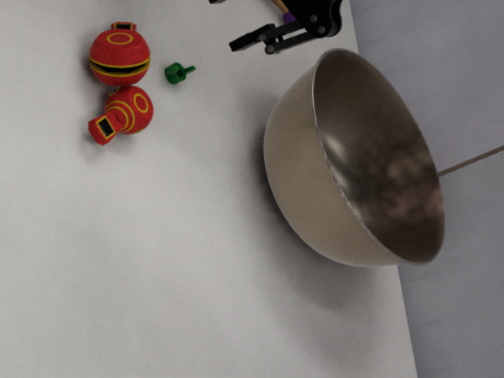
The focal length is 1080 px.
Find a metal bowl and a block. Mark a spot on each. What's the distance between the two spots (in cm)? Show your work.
Metal bowl: at (338, 137), depth ≈ 112.9 cm
Block: at (118, 63), depth ≈ 86.7 cm
Difference in the image plane ≈ 24.2 cm
Depth difference = 112.9 − 86.7 = 26.2 cm
Straight-line distance = √(difference in the image plane² + depth difference²) = √(24.2² + 26.2²) = 35.7 cm
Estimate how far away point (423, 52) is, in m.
1.239
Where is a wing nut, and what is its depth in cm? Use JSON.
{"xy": [177, 75], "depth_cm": 98.6}
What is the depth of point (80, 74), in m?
0.888
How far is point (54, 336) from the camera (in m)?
0.750
